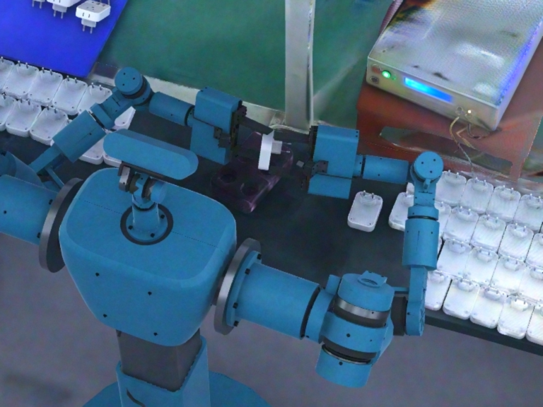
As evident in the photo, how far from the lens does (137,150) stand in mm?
2678

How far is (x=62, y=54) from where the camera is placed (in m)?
3.741

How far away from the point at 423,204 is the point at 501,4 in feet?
1.936

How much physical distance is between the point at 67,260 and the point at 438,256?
0.944 meters

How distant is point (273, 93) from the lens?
3700 mm

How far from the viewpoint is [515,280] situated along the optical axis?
133.50 inches

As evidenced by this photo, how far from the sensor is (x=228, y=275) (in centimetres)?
277.1

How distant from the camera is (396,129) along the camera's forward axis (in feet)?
11.954

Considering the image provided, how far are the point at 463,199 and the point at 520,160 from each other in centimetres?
14.9

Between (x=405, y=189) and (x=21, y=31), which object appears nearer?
(x=405, y=189)

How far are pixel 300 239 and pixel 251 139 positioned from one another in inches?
10.23

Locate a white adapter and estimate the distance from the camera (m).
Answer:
(271, 143), 3.250 m

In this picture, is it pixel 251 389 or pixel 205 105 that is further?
pixel 251 389

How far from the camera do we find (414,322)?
3.134 meters

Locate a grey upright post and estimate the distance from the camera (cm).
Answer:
[302,68], 343.0 cm

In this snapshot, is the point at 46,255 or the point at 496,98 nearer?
the point at 46,255

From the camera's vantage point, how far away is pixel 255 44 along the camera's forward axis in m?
3.782

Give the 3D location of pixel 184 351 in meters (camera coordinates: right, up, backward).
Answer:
(-0.166, -0.282, -3.094)

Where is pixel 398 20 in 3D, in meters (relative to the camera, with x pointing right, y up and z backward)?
(0.275, 0.398, -3.525)
